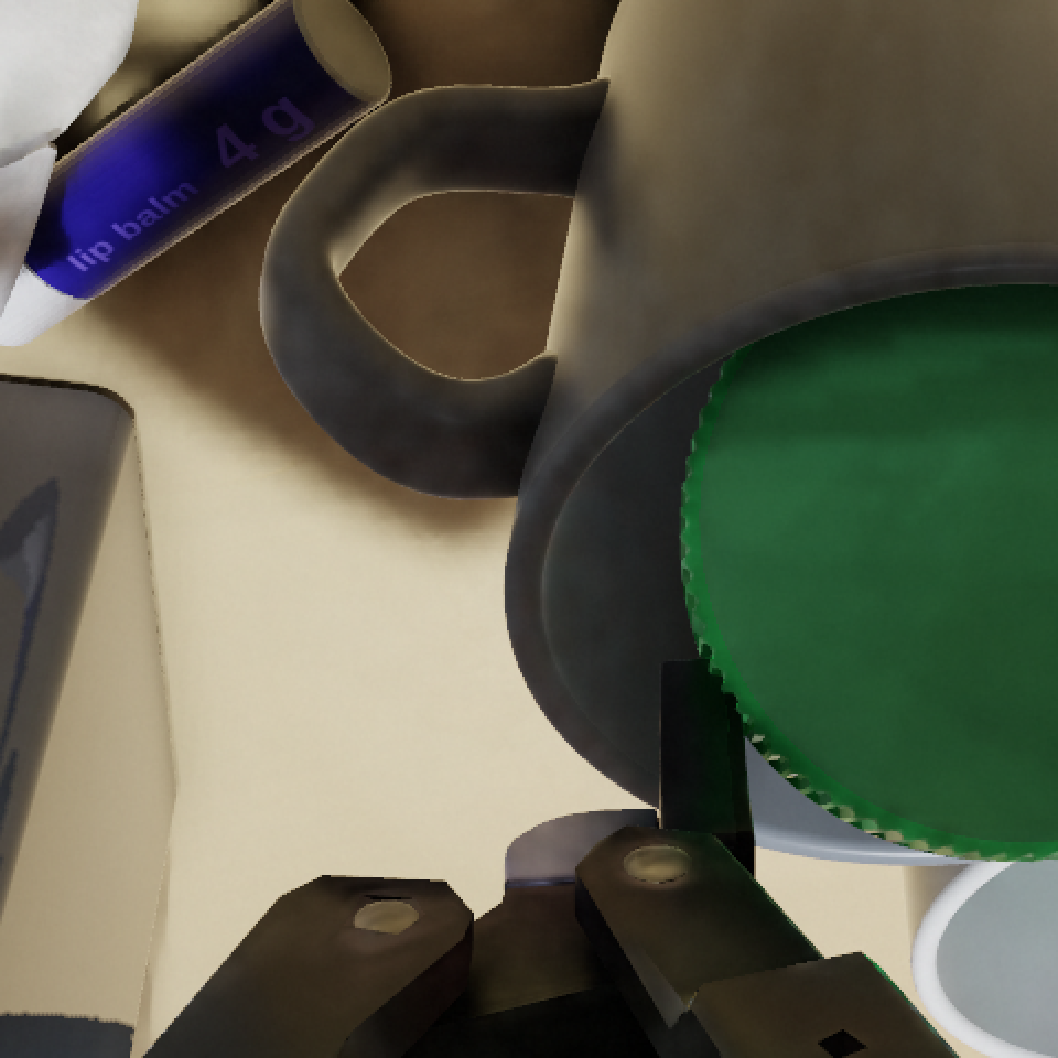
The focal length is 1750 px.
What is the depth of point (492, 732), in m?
0.328
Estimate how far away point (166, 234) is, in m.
0.223
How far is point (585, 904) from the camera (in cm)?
12.0
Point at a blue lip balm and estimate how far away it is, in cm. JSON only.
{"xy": [142, 159], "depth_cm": 21.5}
